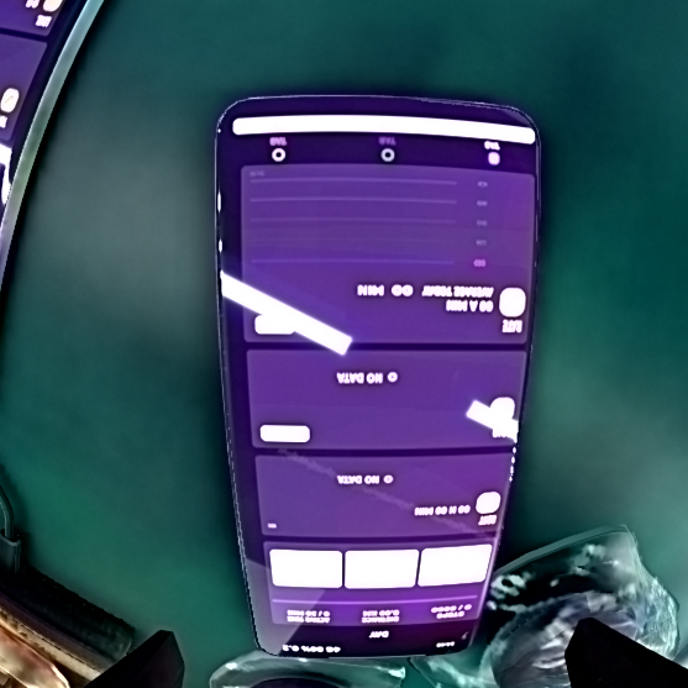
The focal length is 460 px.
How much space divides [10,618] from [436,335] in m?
0.19

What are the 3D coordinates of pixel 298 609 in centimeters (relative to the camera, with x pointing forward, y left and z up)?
(12.2, 1.4, -8.1)

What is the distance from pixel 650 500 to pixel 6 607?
241mm

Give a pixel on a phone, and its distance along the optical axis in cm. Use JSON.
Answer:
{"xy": [373, 323], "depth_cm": 10.1}

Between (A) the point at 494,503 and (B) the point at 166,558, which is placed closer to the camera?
(A) the point at 494,503

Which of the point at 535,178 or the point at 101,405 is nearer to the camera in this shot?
the point at 535,178

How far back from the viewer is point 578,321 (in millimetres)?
111

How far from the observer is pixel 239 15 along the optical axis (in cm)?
9.1

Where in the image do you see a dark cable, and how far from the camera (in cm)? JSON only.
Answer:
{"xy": [9, 541], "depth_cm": 12.4}

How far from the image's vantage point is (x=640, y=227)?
0.342 feet

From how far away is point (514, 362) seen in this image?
0.340 ft

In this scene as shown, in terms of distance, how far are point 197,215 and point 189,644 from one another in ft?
0.52

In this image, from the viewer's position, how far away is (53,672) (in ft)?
0.40

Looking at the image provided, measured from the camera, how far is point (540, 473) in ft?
0.41

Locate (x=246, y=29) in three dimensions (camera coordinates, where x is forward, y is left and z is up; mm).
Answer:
(92, 24, 78)

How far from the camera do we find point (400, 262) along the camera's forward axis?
0.10 metres

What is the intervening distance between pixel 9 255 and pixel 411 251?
113mm

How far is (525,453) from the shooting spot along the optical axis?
0.400 ft
